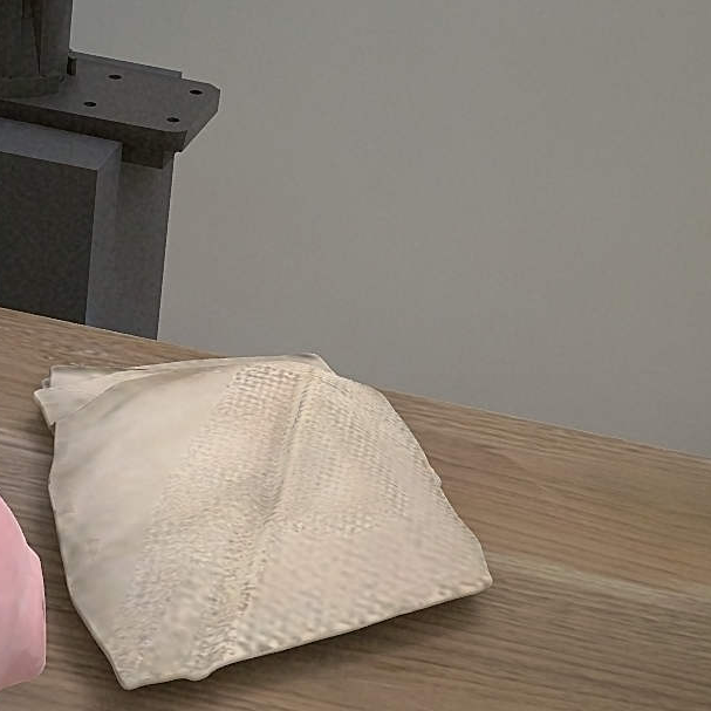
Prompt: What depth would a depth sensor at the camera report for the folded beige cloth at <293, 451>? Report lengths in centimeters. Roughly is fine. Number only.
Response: 91

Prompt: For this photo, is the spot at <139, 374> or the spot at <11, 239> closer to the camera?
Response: spot at <139, 374>

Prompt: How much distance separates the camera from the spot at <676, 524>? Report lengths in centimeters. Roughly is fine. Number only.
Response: 96

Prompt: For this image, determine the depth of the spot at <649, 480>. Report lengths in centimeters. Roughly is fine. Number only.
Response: 98

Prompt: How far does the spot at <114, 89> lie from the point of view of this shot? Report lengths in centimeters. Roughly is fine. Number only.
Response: 125

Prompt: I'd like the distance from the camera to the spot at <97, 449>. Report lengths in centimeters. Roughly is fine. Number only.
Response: 91

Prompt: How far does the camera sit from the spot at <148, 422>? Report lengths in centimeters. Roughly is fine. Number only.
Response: 92

